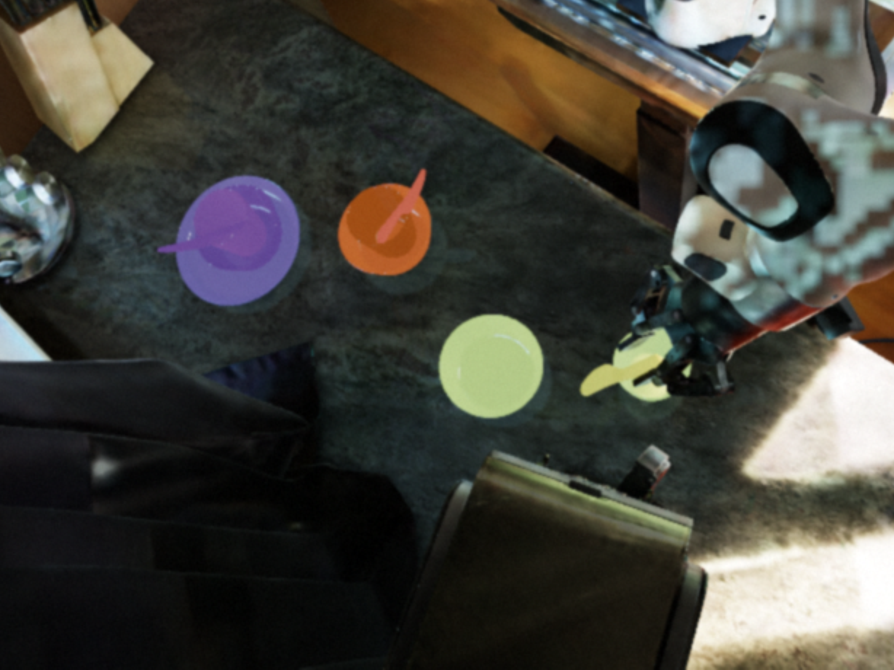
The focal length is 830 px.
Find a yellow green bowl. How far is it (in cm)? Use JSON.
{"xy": [495, 383], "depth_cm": 98.3}
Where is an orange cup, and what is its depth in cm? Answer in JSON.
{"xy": [367, 223], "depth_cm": 105.2}
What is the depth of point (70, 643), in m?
0.507
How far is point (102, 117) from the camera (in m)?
1.249
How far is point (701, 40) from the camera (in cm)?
106.3
